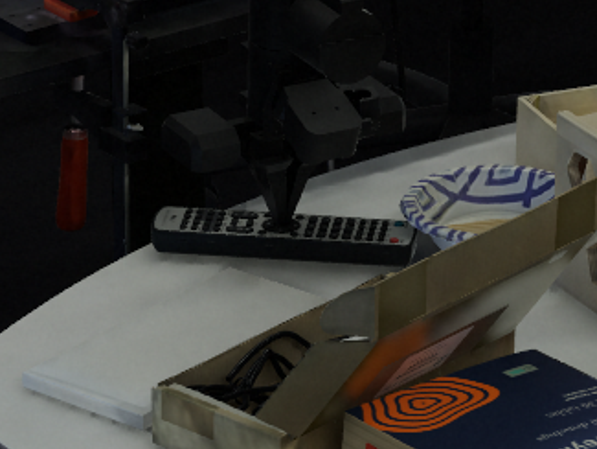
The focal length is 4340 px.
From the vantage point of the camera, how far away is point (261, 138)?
3300 mm

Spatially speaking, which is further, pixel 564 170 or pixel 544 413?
pixel 564 170

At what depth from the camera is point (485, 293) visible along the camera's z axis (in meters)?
3.008

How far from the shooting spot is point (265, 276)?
10.940ft

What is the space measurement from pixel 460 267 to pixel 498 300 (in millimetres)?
100

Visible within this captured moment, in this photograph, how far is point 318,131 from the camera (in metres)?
3.251

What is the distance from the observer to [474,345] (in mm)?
3115

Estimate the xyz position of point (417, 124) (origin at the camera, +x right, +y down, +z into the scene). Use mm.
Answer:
(143, -120, 5226)

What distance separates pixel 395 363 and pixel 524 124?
0.540m

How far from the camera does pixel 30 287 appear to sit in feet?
16.800

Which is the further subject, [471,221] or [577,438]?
[471,221]

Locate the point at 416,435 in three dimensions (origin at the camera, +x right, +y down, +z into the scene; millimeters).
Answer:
(81, 144, 2978)

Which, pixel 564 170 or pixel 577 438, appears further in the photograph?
pixel 564 170

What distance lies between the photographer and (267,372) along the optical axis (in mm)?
3151

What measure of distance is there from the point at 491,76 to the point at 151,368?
2.106 meters

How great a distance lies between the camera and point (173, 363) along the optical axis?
316.4 cm

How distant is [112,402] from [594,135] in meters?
0.420
